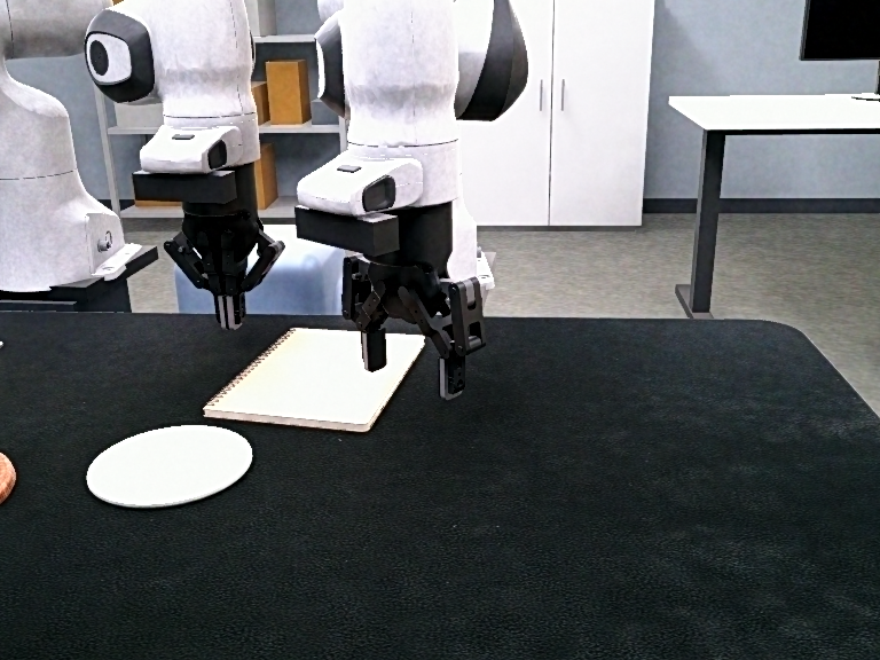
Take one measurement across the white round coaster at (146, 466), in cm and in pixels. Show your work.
Physical size ≈ 12.4 cm
Opposite edges: (87, 480), (251, 453)
Size in pixels = sqrt((251 - 87)^2 + (480 - 453)^2) = 166 px
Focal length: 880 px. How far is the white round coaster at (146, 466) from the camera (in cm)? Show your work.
Depth = focal length * physical size / size in pixels = 880 * 12.4 / 166 = 65.7 cm
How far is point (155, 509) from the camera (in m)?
0.64
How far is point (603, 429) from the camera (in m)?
0.75
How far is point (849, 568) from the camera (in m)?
0.56
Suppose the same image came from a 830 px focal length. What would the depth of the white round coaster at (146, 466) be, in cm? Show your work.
Depth = focal length * physical size / size in pixels = 830 * 12.4 / 166 = 62.0 cm
